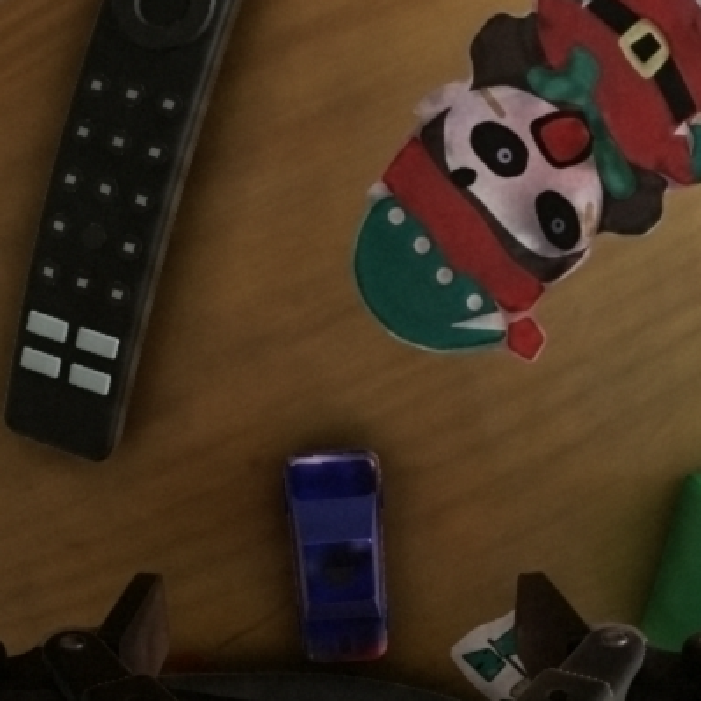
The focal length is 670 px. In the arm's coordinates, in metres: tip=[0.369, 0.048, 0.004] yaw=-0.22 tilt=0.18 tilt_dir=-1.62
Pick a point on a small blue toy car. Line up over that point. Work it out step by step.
Small blue toy car: at (341, 531)
Where the gripper would land: (340, 575)
Gap right in the image ≈ 0.000 m
Gap up in the image ≈ 0.012 m
Image right, in the arm's axes = (cos(yaw), sin(yaw)) = (cos(-0.22), sin(-0.22)) = (0.976, -0.218)
Image up, in the arm's axes = (-sin(yaw), cos(yaw)) = (0.218, 0.976)
Move = gap right · image right + gap up · image up = 0.000 · (0.976, -0.218) + 0.012 · (0.218, 0.976) = (0.003, 0.012) m
Goal = tip + move = (0.369, 0.048) + (0.003, 0.012) = (0.372, 0.060) m
Distance to move = √(0.003² + 0.012²) = 0.012 m
Lined up before the move (within 0.02 m)? 0.012 < 0.02, so yes
